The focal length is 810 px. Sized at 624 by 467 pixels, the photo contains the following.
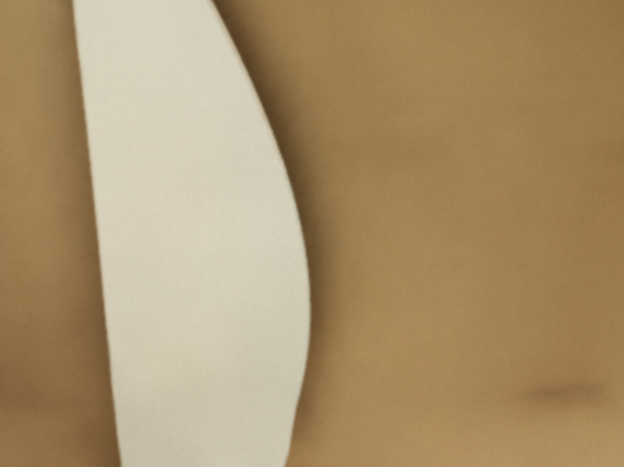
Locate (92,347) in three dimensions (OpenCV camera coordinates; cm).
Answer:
(-3.1, 1.6, 11.2)

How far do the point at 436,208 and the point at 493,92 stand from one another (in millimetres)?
16

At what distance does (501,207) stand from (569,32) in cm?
2.3

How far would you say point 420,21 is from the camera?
0.099m

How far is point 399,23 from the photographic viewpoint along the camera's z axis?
0.323ft

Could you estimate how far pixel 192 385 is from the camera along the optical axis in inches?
3.82

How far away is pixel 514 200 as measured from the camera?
11.2 centimetres

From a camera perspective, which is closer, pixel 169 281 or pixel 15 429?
pixel 169 281

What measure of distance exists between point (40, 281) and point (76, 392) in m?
0.019

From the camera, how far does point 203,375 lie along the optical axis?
97 millimetres

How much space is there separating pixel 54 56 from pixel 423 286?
0.191 feet

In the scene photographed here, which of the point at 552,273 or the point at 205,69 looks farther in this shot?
the point at 552,273

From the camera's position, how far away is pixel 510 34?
0.333 ft

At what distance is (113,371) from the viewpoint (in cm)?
9.4

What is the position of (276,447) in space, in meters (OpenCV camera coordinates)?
(-0.005, 0.028, 0.103)

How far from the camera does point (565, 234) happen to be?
0.116 meters

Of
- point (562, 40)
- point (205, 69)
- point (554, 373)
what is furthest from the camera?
point (554, 373)
